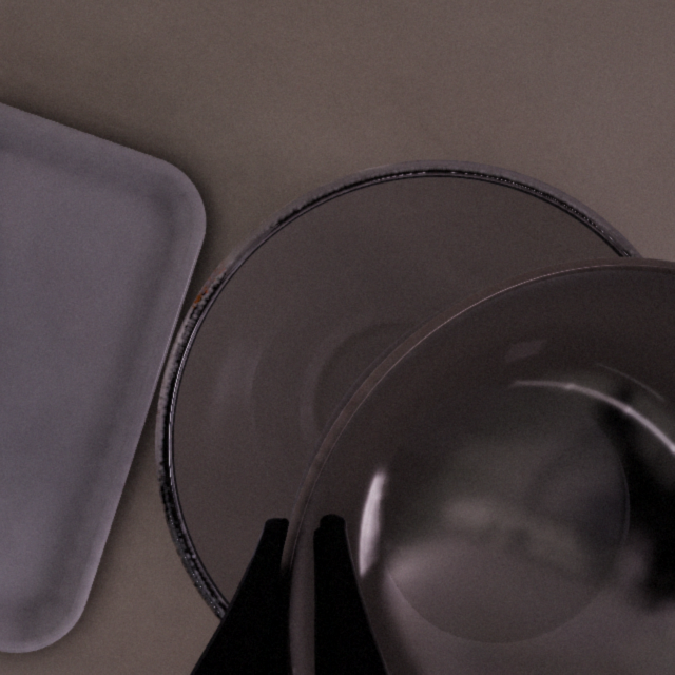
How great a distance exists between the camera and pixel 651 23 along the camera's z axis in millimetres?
256

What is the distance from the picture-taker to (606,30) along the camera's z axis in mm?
253

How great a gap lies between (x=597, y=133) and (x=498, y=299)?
22.2 cm

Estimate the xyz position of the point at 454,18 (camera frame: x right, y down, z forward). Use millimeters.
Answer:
(65, -179, 244)

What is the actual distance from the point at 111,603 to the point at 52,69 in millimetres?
284

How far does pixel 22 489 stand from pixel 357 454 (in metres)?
0.205

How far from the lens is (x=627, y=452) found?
5.33 inches

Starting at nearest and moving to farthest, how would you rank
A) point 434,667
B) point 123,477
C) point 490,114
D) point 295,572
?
point 295,572 < point 434,667 < point 123,477 < point 490,114

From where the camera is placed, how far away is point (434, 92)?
0.802 feet

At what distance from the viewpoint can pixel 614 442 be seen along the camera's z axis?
136 millimetres

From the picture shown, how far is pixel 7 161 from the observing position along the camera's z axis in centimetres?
22.1

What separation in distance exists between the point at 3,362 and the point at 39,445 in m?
0.047

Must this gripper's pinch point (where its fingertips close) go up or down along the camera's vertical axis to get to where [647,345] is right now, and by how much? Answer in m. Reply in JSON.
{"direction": "up", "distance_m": 0.045}

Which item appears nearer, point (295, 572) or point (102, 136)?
point (295, 572)

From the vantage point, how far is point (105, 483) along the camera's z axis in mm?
224

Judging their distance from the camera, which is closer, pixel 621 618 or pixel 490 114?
pixel 621 618

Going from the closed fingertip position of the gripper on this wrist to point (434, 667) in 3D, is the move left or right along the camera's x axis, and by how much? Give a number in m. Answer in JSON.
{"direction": "right", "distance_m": 0.035}

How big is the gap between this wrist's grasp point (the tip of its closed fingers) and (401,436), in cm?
4.4

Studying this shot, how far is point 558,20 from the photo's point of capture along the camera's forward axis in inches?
9.85

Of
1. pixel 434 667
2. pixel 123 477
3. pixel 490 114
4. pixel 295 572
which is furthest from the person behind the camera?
pixel 490 114

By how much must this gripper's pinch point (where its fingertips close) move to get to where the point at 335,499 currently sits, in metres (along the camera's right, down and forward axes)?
(0.007, -0.004, 0.017)

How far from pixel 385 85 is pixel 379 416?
203 millimetres

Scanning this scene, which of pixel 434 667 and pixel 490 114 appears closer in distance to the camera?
pixel 434 667

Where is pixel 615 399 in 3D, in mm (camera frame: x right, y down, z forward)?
(84, 19, 132)

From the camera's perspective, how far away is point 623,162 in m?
0.257

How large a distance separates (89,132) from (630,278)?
253 mm

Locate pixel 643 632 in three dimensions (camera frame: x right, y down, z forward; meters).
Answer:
(0.090, 0.087, 0.128)
